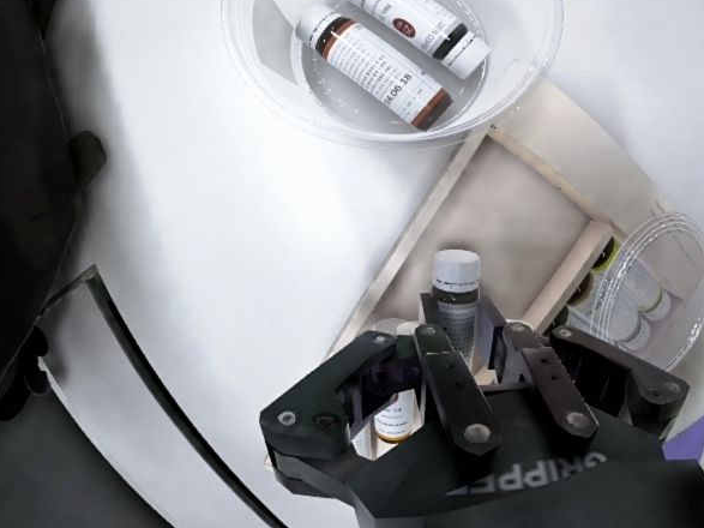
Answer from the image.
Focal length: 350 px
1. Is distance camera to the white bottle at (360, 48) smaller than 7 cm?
Nope
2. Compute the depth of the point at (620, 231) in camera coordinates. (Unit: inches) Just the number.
5.7
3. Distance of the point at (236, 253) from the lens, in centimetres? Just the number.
19.3
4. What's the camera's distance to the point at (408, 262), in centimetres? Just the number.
18.4
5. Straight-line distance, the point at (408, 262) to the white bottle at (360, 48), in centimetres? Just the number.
11.0
